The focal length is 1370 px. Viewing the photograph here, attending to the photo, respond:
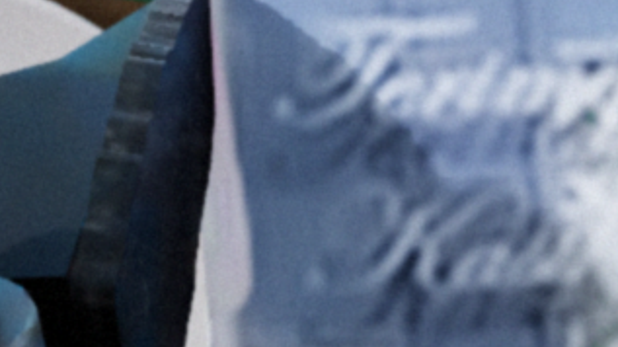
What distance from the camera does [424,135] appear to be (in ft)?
0.411

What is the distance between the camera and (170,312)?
9.6 centimetres

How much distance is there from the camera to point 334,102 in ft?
0.413

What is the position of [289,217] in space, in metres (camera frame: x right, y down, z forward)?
(-0.002, 0.004, 0.126)

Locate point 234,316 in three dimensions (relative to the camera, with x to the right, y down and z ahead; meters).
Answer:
(-0.007, 0.013, 0.127)

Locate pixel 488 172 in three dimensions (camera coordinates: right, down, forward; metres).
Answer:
(0.016, 0.000, 0.125)

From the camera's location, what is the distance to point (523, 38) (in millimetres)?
125

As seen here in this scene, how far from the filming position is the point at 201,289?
0.179 m

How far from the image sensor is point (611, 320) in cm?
12.4

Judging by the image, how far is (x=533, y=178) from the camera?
0.125 m

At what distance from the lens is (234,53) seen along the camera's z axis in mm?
127

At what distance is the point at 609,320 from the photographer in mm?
124
